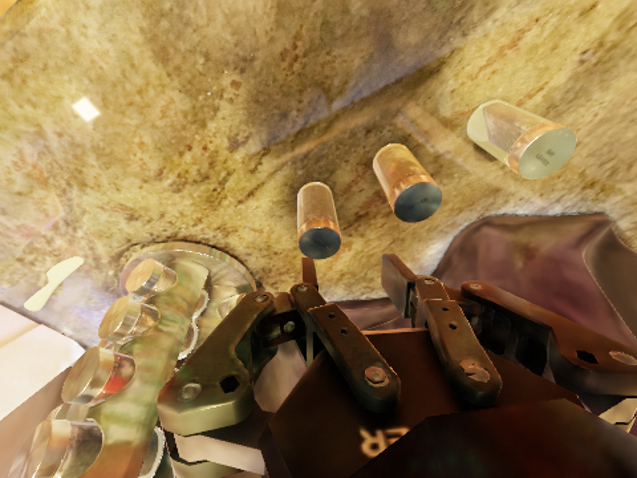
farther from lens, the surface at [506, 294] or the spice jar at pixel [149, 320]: spice jar at pixel [149, 320]
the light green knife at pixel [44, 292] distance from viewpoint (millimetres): 416
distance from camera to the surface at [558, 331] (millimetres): 94
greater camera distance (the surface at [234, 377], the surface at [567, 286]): surface at [567, 286]
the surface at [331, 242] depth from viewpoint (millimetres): 278
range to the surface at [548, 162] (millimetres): 239
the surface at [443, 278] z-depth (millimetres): 426
